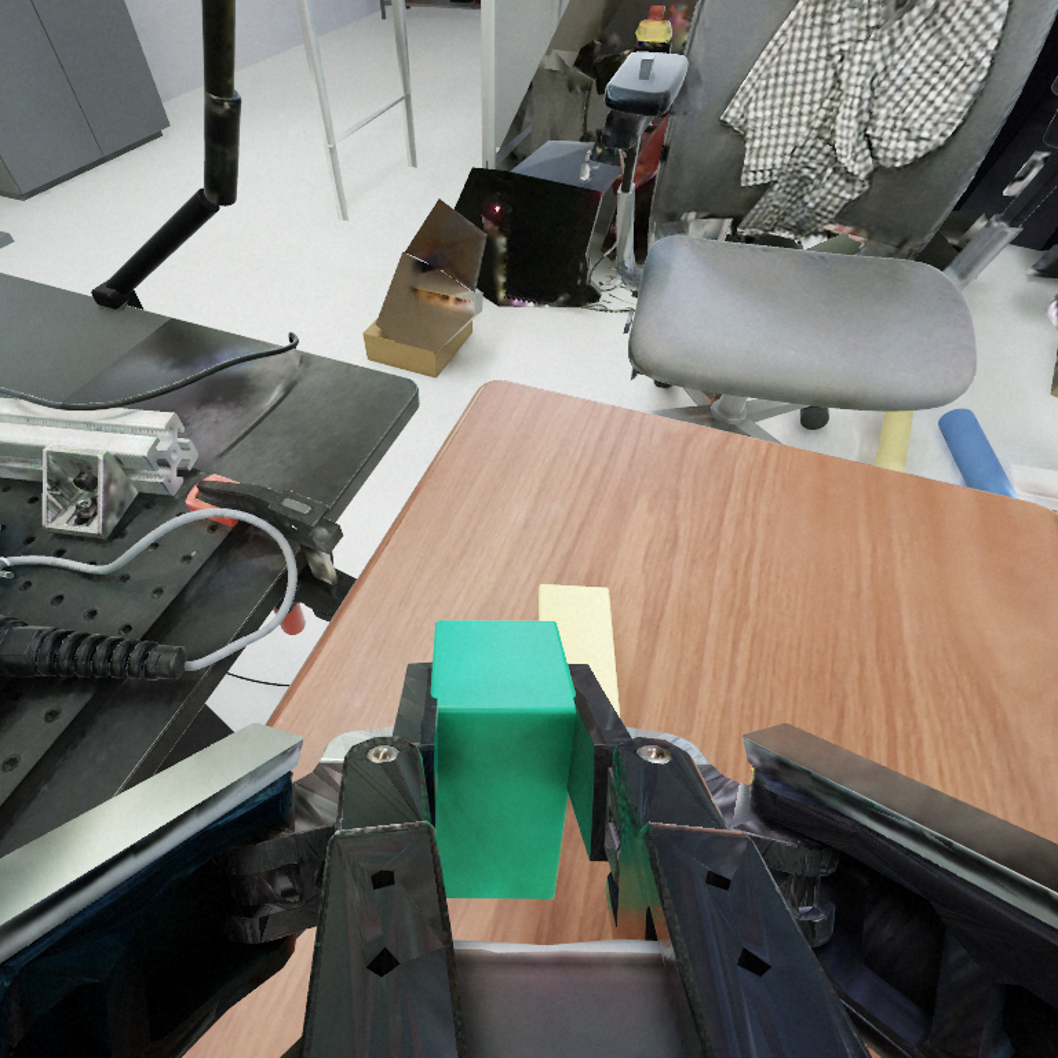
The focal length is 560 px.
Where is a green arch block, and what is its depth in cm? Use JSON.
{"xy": [495, 850], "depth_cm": 12.5}
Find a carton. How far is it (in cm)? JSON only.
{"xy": [444, 241], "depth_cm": 139.4}
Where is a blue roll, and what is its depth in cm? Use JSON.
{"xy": [984, 474], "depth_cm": 122.4}
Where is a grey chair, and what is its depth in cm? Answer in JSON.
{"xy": [777, 75], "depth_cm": 88.1}
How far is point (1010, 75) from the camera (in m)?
0.784
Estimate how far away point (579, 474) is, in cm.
33.8
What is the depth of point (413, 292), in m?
1.420
